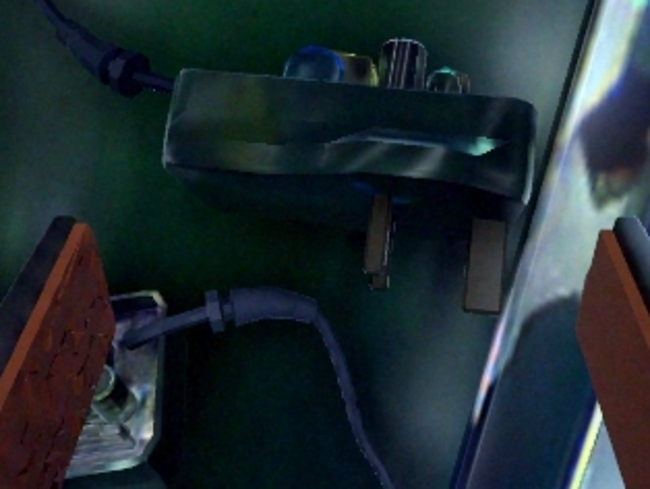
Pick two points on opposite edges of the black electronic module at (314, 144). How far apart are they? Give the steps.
True size ≈ 7.1 cm
Edge pixels: (170, 109), (528, 198)
Apparent size = sqrt((528 - 170)^2 + (198 - 109)^2) = 369 px
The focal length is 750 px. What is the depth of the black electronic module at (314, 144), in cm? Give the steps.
Depth = focal length * true size / apparent size = 750 * 7.1 / 369 = 14.4 cm
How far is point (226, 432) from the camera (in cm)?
20.6
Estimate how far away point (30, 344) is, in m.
0.10
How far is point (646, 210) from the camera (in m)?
0.18
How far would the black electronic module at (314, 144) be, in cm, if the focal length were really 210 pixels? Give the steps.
Depth = focal length * true size / apparent size = 210 * 7.1 / 369 = 4.0 cm
